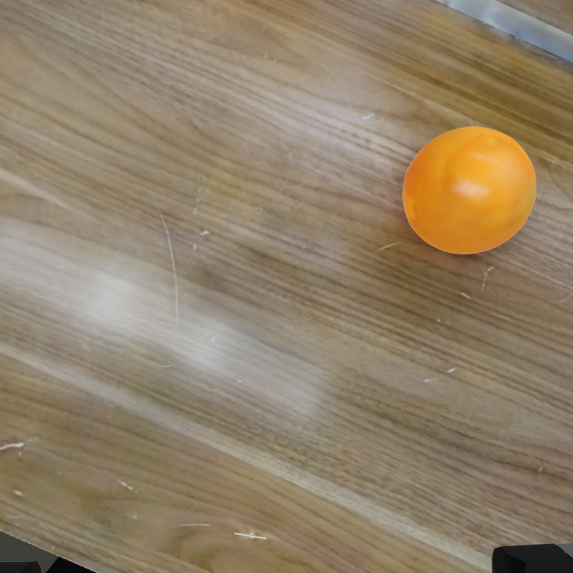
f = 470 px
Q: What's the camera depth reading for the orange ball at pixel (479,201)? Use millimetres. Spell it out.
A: Two hundred fifty-eight millimetres
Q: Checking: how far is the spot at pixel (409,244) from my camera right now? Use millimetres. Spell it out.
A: Three hundred thirty-one millimetres
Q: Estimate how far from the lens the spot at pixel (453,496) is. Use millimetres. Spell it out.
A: Three hundred twenty-nine millimetres
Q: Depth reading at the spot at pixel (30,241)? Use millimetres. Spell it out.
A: Three hundred twenty millimetres
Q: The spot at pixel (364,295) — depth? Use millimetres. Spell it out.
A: Three hundred twenty-nine millimetres
